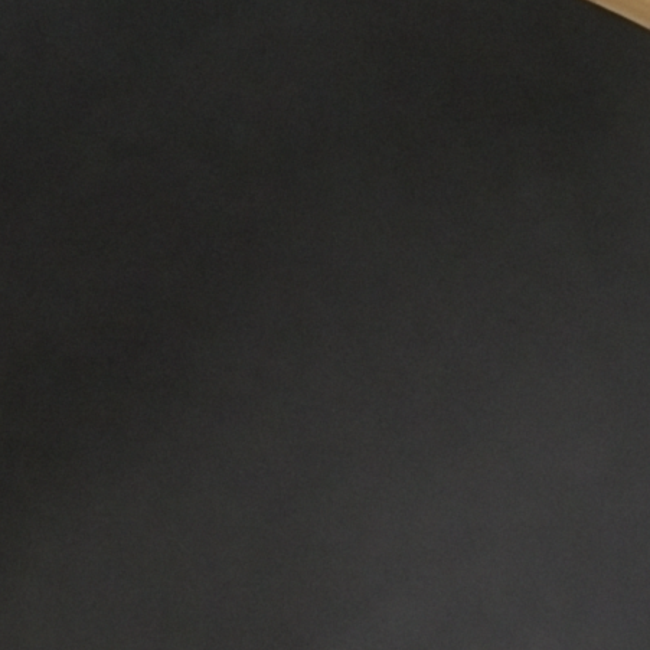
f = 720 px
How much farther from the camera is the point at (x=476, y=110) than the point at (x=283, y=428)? 5.1 cm.
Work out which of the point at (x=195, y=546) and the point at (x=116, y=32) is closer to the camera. The point at (x=195, y=546).
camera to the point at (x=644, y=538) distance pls 22.9 cm.
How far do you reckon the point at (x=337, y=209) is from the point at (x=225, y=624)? 14.0 cm.
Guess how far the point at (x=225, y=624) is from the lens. 19.6 cm.
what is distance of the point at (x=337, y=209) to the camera 24.4 cm.
